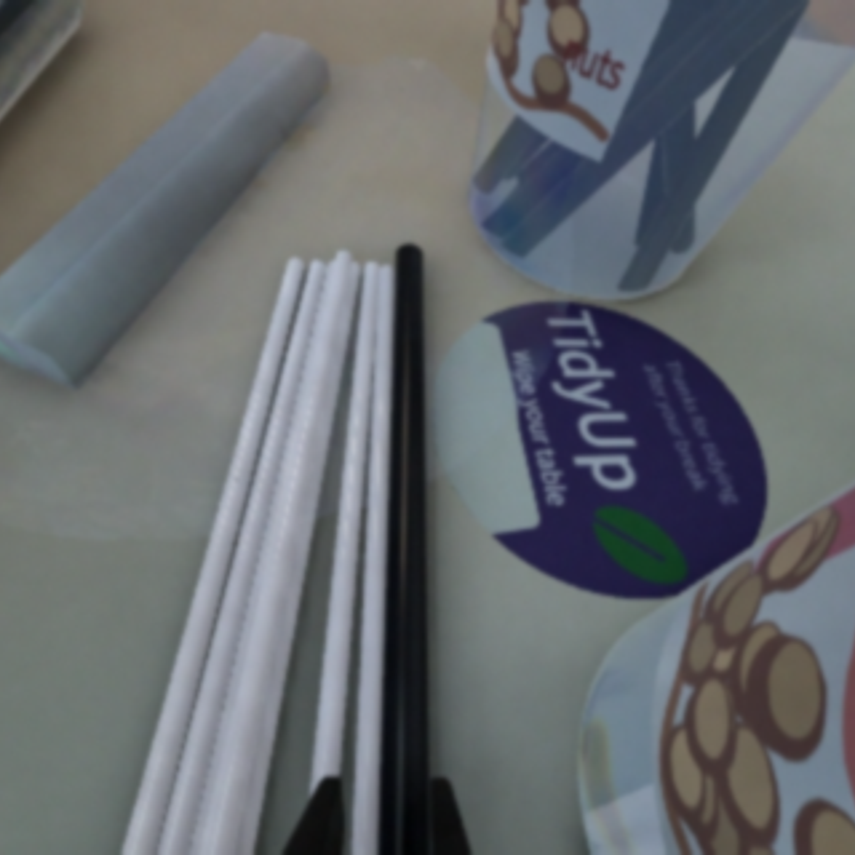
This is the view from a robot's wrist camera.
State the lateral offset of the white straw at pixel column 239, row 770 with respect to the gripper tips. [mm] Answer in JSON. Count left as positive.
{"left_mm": 31}
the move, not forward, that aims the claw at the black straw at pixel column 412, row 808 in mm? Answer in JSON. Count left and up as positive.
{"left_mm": -4, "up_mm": -16}
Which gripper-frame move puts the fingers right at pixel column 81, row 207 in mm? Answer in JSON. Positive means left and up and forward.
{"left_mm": 109, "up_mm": 100, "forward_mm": 129}
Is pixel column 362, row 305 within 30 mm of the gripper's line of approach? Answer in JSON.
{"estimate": false}
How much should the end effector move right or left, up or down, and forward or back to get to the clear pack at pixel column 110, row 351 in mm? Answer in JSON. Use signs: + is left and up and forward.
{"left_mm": 95, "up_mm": 57, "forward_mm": 103}
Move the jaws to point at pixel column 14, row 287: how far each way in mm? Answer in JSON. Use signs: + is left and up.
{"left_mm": 115, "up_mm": 78}
